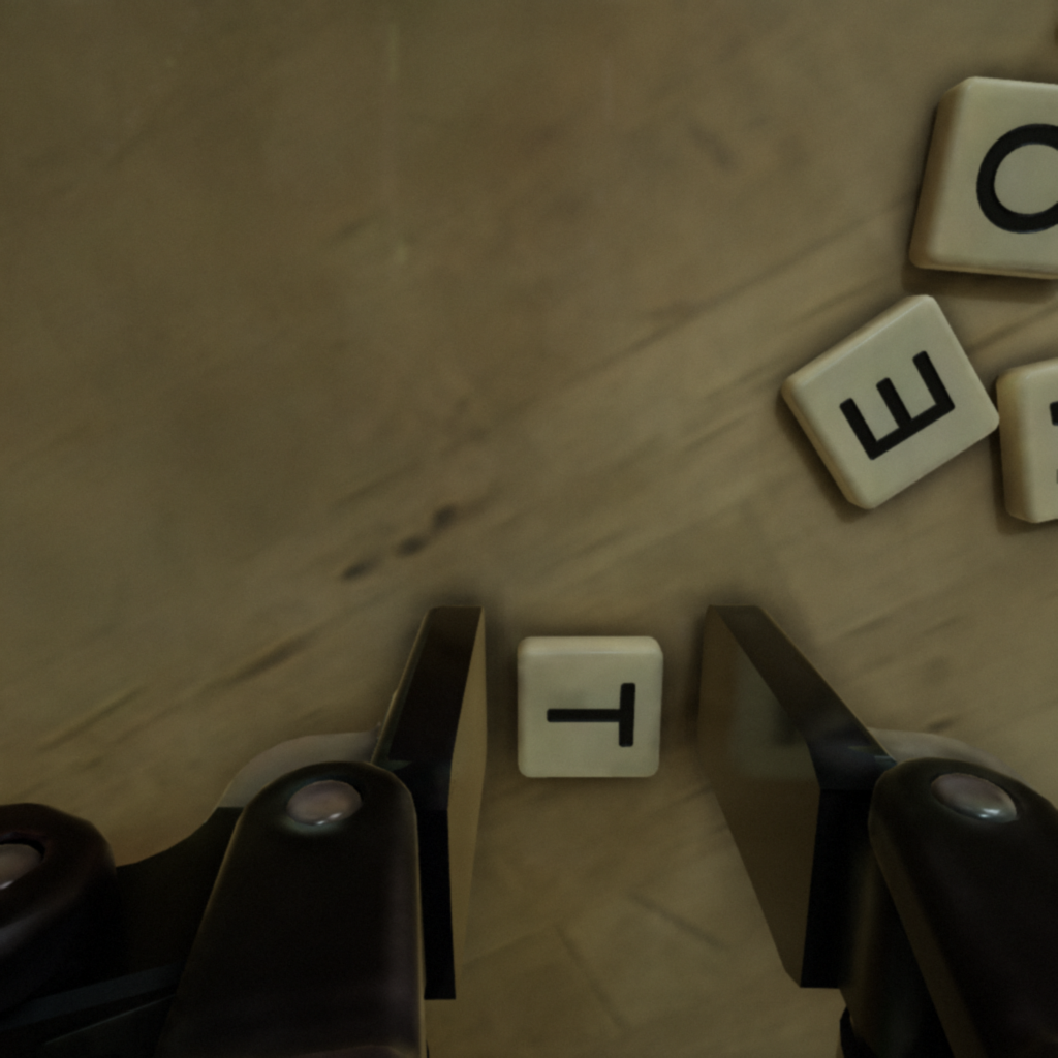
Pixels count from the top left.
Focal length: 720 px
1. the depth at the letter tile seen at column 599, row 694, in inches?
That's 3.7 in.
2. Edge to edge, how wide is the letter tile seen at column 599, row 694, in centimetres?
Probably around 1.9 cm.
